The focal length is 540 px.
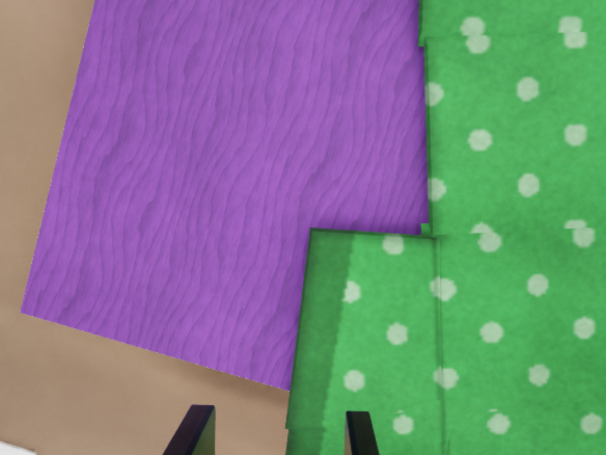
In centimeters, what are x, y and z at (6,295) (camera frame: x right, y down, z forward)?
(-17.0, 3.9, 31.7)

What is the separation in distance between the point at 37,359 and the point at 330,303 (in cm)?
20.2

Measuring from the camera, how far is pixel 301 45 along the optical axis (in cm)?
21.1

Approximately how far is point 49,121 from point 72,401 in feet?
0.530

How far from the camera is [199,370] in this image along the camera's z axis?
0.315 metres

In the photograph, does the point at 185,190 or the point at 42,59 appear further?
the point at 42,59

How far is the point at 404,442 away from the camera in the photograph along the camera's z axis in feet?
0.714

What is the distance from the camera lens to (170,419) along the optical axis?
318 millimetres

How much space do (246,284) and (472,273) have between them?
0.090 metres

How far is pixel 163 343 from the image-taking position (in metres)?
0.223

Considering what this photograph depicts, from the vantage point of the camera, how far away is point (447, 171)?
207 mm

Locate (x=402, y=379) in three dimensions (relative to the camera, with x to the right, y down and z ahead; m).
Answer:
(0.040, 0.061, 0.214)

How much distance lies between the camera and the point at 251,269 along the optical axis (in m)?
0.219

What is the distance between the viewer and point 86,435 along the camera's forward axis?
0.321 meters

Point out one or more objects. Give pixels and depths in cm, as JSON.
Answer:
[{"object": "board", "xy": [319, 58], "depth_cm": 21.1}]

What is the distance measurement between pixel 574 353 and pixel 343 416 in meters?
0.094

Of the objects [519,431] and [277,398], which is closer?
[519,431]
